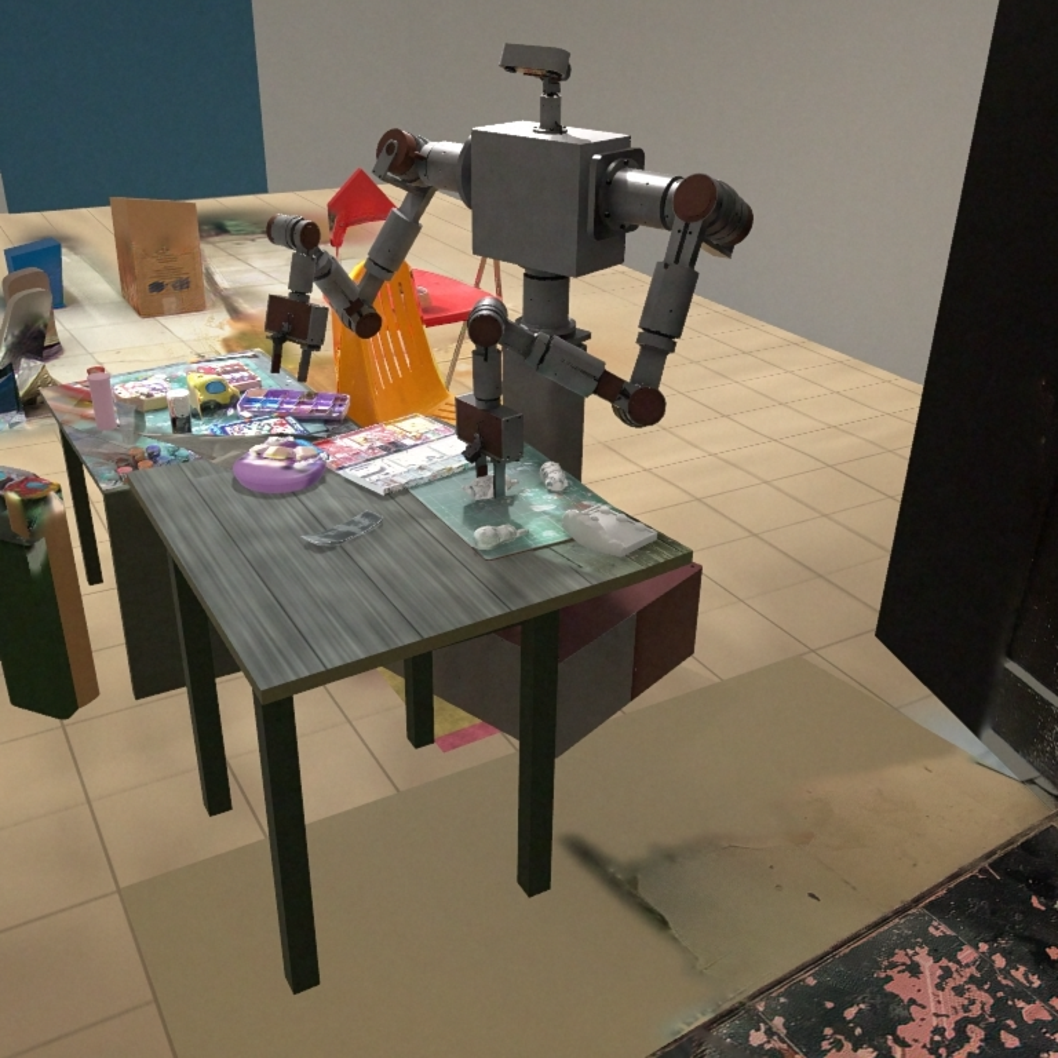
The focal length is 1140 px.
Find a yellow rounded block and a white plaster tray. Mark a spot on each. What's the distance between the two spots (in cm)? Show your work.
Yellow rounded block: at (207, 400), depth ≈ 283.0 cm
White plaster tray: at (624, 539), depth ≈ 196.7 cm
Offset across the image ≈ 102.2 cm
Depth offset = 283.0 − 196.7 = 86.3 cm
Total distance = √(offset across the image² + depth offset²) = √(102.2² + 86.3²) = 133.8 cm
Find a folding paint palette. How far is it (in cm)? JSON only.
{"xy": [415, 455], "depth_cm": 228.0}
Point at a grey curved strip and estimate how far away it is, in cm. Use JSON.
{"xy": [343, 533], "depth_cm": 198.5}
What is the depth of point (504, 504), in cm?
210.3
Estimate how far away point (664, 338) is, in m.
2.07
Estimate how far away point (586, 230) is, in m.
2.27
